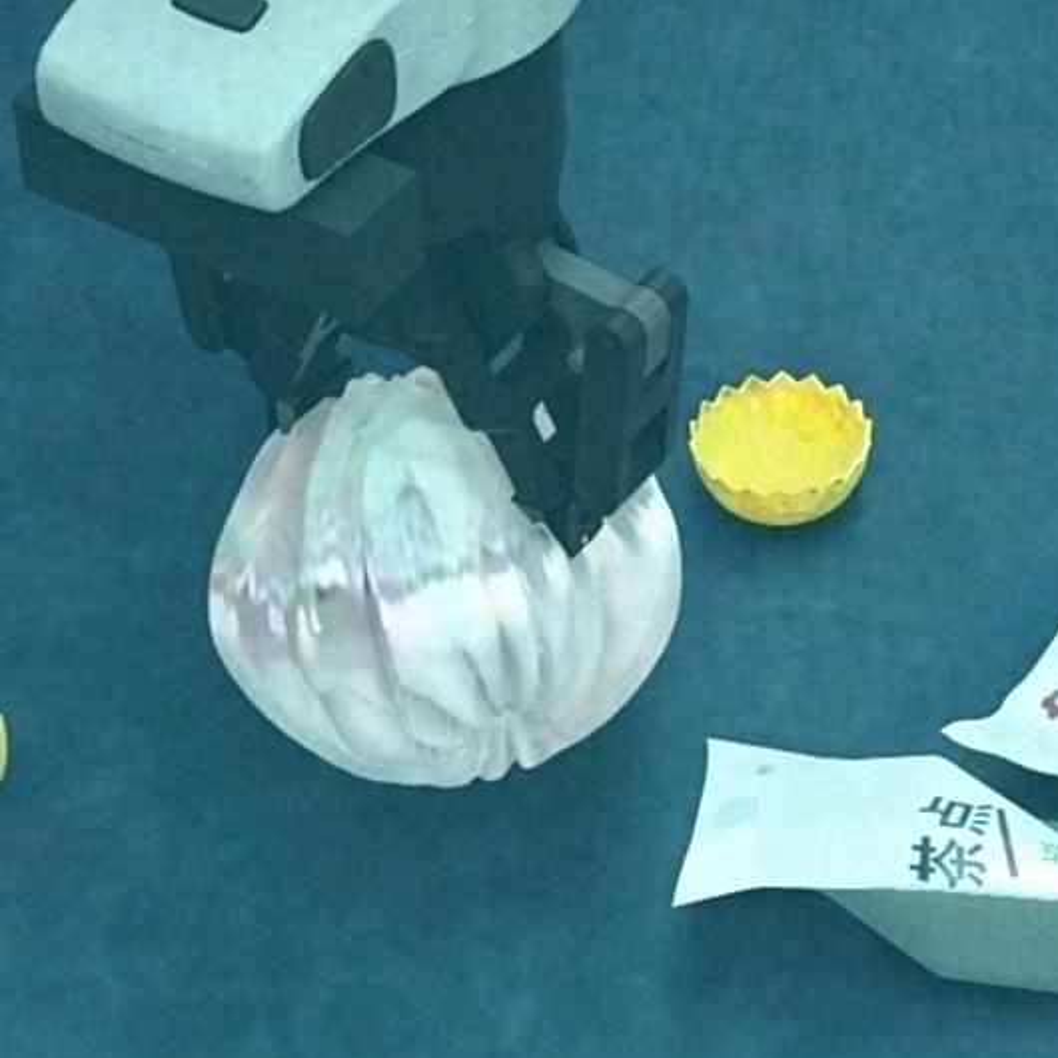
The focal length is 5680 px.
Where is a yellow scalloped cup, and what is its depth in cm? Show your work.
Location: (757, 462)
Opposite edges: (690, 448), (868, 448)
Apparent span = 868 - 690 = 178 px
True span ≈ 4.7 cm
Distance = focal length · true span / apparent span = 5680 · 4.7 / 178 = 150.0 cm
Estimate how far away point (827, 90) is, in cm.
163.4
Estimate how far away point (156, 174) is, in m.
1.214
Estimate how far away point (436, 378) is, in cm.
135.3
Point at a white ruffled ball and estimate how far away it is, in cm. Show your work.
Location: (438, 653)
Opposite edges: (237, 498), (638, 688)
Apparent span = √((638 - 237)² + (688 - 498)²) = 444 px
True span ≈ 10.6 cm
Distance = focal length · true span / apparent span = 5680 · 10.6 / 444 = 135.6 cm
